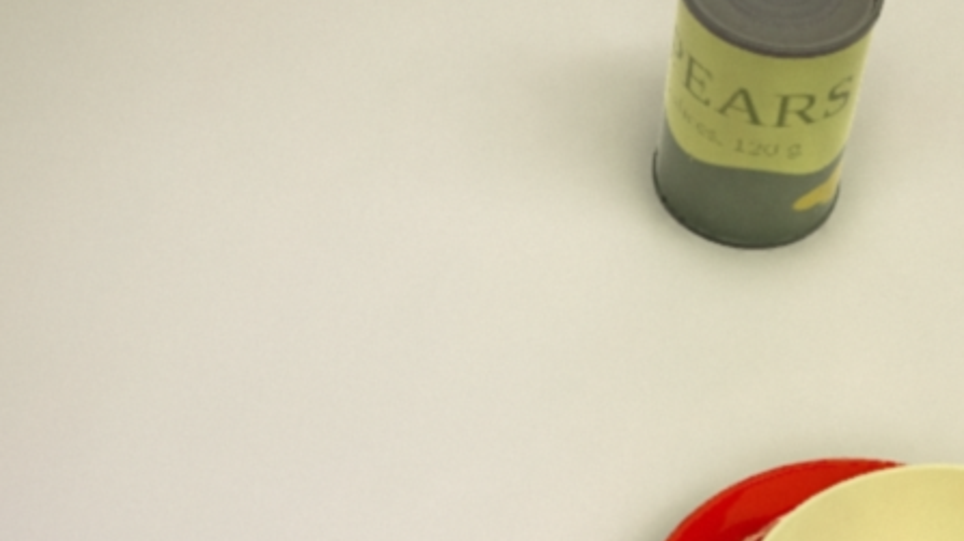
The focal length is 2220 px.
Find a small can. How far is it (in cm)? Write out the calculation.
Pixel: (786, 14)
Edges: (666, 79), (855, 103)
Span in the image = sqrt((855 - 666)**2 + (103 - 79)**2) = 191 px
Actual span ~ 4.1 cm
Depth = focal length * actual span / span in the image = 2220 * 4.1 / 191 = 47.7 cm
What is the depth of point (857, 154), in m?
0.519
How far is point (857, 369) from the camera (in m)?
0.480
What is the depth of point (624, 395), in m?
0.470
